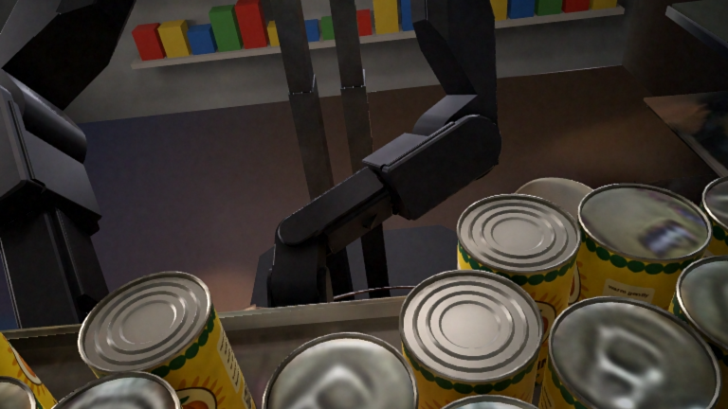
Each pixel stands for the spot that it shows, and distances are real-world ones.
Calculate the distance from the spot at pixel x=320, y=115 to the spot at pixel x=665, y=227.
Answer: 84.4 centimeters
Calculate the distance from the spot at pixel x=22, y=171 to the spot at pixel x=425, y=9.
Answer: 48.9 centimeters
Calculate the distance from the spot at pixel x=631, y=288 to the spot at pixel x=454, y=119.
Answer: 49.3 centimeters
